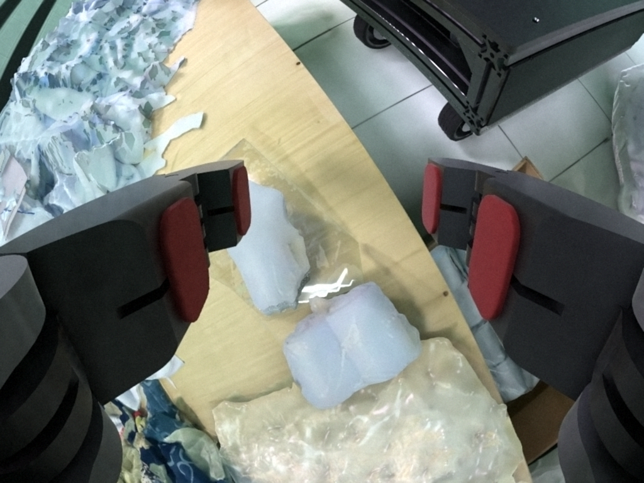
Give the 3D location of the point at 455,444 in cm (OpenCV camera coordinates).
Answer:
(11.0, 16.7, 18.4)

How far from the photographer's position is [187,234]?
7.8cm

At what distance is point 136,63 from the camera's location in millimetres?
385

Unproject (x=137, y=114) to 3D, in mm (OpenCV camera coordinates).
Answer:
(-283, -195, 360)

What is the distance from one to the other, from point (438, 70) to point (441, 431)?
0.422 metres

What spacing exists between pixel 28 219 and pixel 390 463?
562 millimetres

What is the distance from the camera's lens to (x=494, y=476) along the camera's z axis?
0.160 meters

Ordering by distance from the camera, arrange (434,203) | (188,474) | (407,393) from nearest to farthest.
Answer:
(434,203) → (407,393) → (188,474)

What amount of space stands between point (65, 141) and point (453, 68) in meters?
0.559

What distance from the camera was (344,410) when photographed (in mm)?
243

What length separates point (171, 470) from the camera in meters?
0.263

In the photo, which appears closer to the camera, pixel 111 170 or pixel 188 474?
pixel 188 474

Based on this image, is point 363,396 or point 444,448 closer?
point 444,448

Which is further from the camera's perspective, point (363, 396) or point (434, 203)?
point (363, 396)

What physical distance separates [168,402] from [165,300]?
361 millimetres

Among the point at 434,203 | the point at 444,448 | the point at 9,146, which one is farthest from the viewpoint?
the point at 9,146

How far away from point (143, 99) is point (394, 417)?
530 mm

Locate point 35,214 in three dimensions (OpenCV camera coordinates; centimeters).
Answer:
(-43.0, -4.1, 29.1)

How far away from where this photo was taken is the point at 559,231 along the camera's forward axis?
48mm

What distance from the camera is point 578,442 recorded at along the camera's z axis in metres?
0.030

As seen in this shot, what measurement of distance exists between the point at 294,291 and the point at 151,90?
0.416m

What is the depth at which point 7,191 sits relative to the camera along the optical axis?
278mm

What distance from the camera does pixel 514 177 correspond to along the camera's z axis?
0.090 metres
